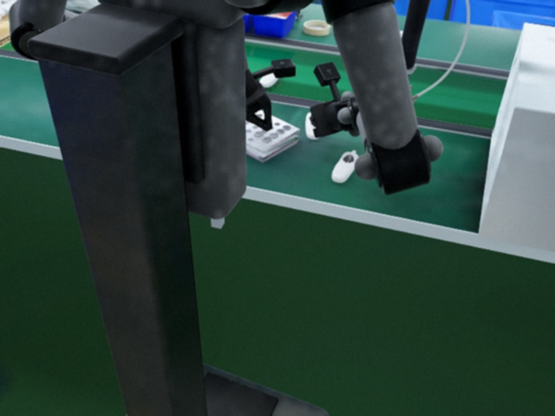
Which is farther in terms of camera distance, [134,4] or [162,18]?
[134,4]

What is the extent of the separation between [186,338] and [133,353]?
8.3 cm

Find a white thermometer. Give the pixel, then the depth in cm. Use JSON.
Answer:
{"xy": [343, 168], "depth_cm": 115.0}

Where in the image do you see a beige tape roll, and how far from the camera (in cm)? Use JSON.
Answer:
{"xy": [309, 29], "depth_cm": 174.8}

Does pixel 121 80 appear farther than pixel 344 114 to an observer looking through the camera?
No

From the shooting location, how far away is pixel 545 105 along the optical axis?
86.5 centimetres

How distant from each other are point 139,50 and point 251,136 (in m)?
0.665

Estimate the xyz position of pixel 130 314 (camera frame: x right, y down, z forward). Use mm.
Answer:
(-203, 147, 790)

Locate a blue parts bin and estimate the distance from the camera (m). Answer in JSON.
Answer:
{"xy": [277, 31], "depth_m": 1.711}

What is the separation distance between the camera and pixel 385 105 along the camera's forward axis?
0.696m

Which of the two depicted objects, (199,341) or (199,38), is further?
(199,341)

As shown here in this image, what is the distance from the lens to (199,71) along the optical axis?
67.7 cm

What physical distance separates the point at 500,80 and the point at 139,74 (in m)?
1.251

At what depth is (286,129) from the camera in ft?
4.072

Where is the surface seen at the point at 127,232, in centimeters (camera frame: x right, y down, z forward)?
(-18.0, 3.0, 68.7)

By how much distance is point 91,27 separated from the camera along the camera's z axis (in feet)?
1.954

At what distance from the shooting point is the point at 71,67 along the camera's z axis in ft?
1.863

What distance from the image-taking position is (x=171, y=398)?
2.919 ft

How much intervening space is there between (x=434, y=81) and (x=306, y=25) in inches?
18.79

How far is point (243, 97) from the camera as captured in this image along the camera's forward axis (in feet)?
2.490
